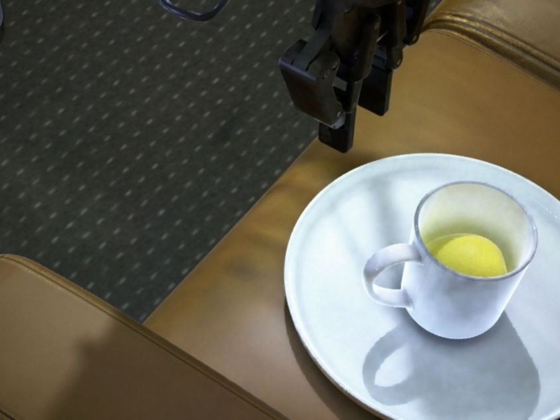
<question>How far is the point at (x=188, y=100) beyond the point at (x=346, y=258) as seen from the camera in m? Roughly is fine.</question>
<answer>About 0.8 m further away.</answer>
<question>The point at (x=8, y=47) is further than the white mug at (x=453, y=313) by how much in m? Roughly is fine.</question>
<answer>The gap is 0.9 m.</answer>
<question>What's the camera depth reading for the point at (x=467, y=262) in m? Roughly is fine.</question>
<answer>Approximately 1.2 m.</answer>
